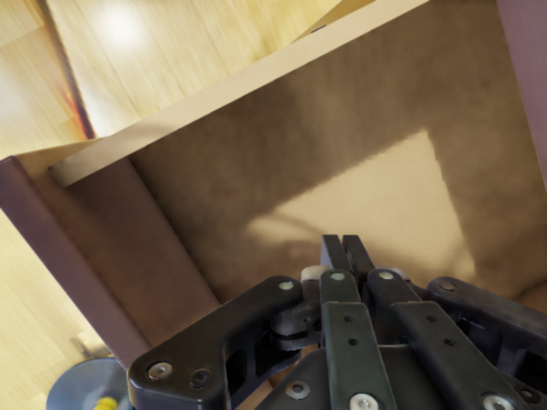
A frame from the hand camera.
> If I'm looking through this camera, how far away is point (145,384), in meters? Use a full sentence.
Seen from the camera, point (145,384) lies at a depth of 0.079 m.
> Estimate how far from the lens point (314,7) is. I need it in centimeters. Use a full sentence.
The depth of point (314,7) is 105.1 cm.
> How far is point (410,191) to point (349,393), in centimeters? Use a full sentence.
Taking depth into account, point (410,191) and point (349,393) are 29.5 cm apart.
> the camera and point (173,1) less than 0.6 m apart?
No
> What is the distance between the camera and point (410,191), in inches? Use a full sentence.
Point (410,191) lies at roughly 13.4 in from the camera.
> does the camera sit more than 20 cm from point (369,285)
No
